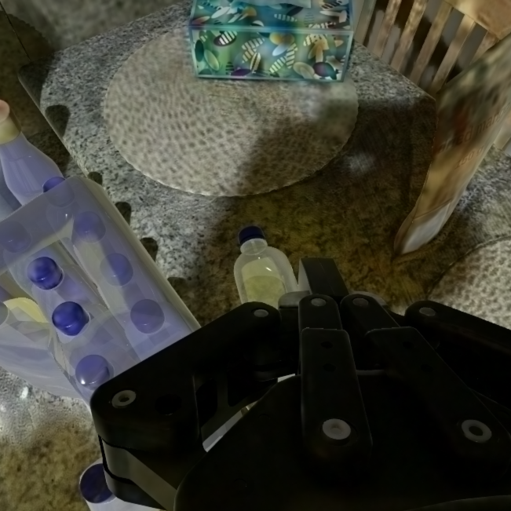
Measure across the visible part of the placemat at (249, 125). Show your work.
Actual size ≈ 36.4 cm
Endpoints: (107, 88), (341, 149)
Size in the image = √((341 - 107)² + (149 - 88)²) = 242 px
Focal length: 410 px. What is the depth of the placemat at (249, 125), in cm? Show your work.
Depth = focal length × actual size / size in the image = 410 × 36.4 / 242 = 61.7 cm
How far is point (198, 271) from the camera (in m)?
0.49
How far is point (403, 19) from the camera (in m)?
1.15
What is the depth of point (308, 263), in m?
0.16
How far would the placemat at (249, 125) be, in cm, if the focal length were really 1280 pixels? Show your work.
Depth = focal length × actual size / size in the image = 1280 × 36.4 / 242 = 192.5 cm
